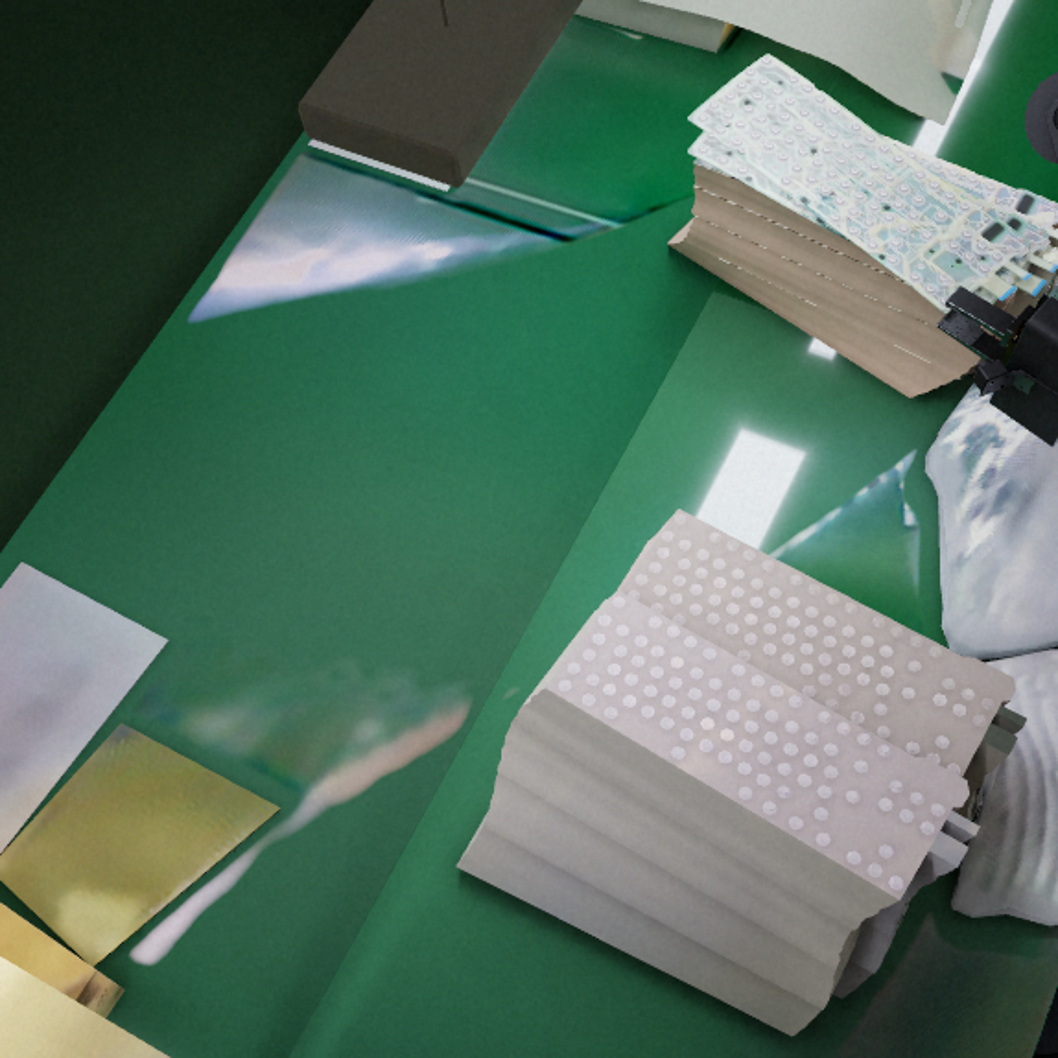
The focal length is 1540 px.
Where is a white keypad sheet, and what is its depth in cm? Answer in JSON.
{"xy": [942, 233], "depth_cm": 152.5}
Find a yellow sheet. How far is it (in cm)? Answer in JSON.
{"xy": [107, 859], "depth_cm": 156.7}
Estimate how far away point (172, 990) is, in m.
1.499
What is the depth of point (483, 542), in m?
1.688
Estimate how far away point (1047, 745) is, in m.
1.473
